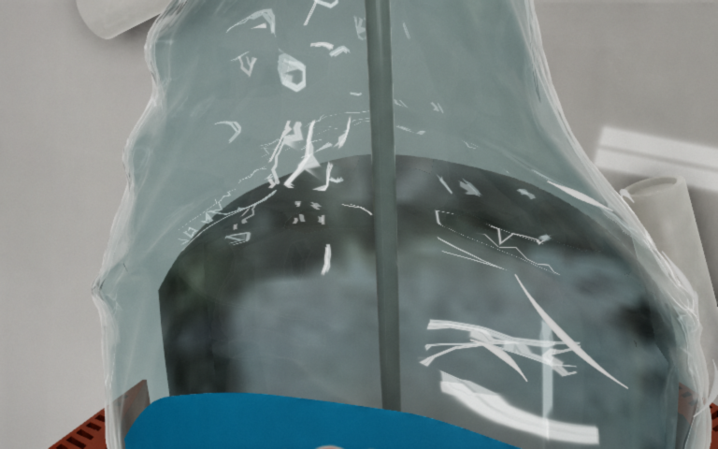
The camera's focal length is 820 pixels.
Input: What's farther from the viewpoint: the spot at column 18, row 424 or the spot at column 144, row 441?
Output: Farther: the spot at column 18, row 424
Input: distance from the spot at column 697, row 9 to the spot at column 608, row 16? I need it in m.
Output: About 0.024 meters.
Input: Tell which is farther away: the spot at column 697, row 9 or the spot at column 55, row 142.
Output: The spot at column 55, row 142 is the more distant one.
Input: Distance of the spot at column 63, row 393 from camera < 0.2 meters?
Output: no
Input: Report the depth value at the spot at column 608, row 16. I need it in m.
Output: Close to 0.237 meters.
